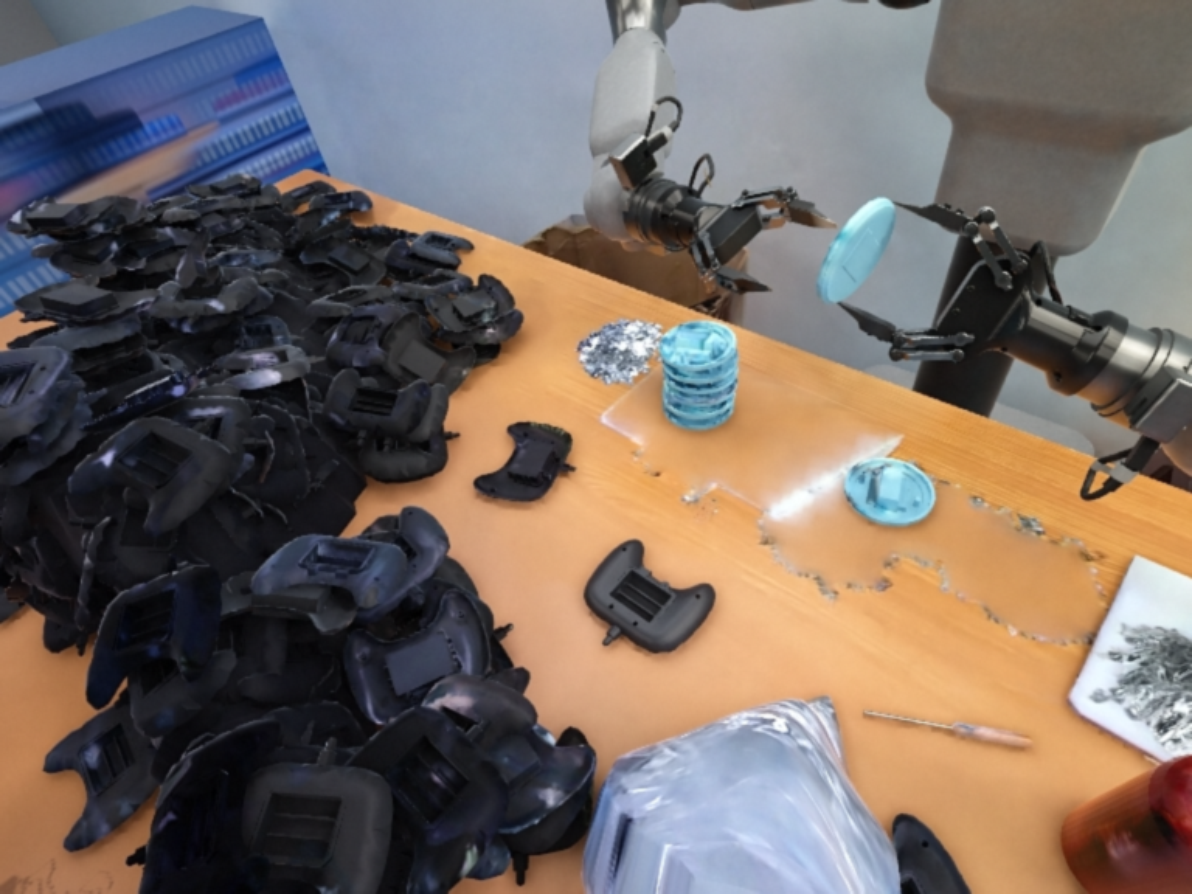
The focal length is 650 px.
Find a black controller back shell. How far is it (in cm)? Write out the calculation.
Location: (675, 613)
Edges: (592, 574), (692, 636)
Apparent size = √((692 − 592)² + (636 − 574)²) = 118 px
Actual size ≈ 11.6 cm
Depth = focal length × actual size / apparent size = 650 × 11.6 / 118 = 63.9 cm
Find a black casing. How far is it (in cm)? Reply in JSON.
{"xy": [151, 634], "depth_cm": 50.2}
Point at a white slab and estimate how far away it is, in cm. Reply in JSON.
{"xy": [1152, 599], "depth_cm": 57.9}
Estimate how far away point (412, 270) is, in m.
1.078
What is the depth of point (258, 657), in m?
0.526
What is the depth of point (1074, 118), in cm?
70.5
